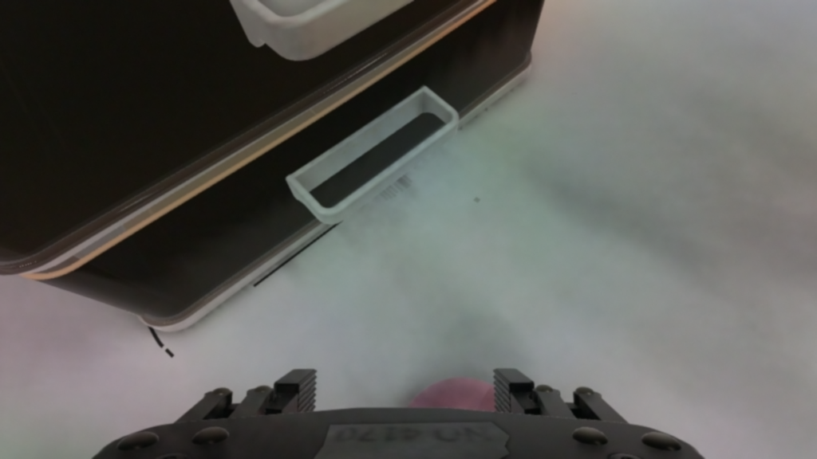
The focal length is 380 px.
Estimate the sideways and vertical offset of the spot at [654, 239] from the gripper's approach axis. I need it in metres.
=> right 0.161 m, up 0.066 m
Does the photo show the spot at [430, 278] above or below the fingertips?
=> above
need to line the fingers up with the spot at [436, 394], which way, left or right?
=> right
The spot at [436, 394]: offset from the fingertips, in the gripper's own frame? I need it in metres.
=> right 0.014 m, down 0.011 m, forward 0.048 m
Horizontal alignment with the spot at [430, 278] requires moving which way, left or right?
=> right
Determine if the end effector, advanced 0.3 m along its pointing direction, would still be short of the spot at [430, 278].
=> no
